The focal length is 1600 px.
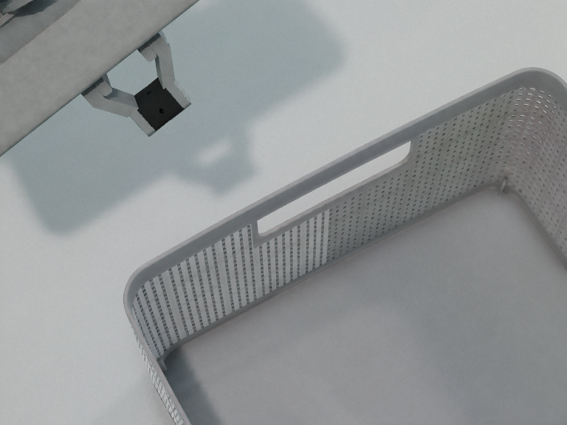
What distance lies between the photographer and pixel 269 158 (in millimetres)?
1044

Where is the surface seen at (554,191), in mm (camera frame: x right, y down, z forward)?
(168, -13, 992)

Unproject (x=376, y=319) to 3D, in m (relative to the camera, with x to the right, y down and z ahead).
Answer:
(0.058, 0.066, 0.995)

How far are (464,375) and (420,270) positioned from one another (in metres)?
0.07

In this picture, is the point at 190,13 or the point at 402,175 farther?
the point at 190,13

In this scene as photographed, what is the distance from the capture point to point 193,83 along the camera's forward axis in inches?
41.93

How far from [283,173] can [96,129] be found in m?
0.13

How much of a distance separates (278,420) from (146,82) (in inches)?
9.88

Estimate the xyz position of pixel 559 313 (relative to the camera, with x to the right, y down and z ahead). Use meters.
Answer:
(0.173, 0.063, 1.004)

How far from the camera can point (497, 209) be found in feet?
3.39

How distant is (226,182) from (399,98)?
13.3 cm

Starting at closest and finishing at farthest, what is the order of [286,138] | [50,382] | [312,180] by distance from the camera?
[312,180] < [50,382] < [286,138]

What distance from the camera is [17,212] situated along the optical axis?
3.335 feet

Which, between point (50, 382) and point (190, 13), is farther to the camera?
point (190, 13)

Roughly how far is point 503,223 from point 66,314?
285 mm

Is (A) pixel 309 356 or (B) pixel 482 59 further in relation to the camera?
(B) pixel 482 59

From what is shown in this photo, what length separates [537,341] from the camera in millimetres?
994

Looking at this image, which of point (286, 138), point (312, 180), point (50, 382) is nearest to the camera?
point (312, 180)

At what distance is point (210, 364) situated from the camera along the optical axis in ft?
3.20

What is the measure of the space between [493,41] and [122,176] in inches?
10.70

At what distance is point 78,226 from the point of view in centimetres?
101.5

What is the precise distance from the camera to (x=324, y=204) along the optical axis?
3.069 feet

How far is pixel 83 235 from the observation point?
3.322 feet
